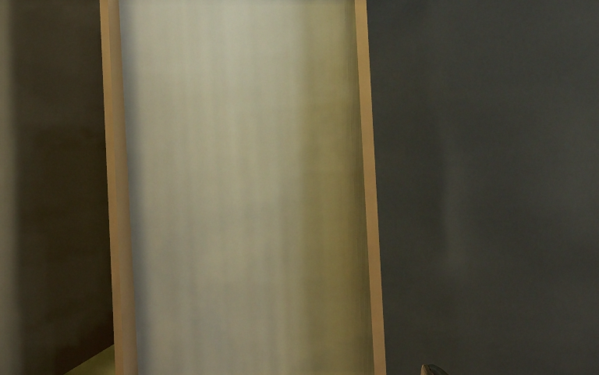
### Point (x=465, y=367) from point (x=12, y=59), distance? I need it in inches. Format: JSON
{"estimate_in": 17.8}

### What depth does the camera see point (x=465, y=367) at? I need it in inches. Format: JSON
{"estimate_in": 15.3}

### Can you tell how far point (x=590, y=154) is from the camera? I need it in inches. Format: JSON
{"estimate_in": 14.4}

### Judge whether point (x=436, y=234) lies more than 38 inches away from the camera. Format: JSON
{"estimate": false}

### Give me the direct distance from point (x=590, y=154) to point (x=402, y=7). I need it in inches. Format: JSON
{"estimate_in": 9.9}

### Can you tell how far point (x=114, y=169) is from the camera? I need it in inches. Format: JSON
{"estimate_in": 2.2}

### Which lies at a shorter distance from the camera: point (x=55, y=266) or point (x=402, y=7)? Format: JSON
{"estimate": "point (x=55, y=266)"}

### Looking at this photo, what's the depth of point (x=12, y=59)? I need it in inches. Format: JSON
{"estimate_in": 2.7}

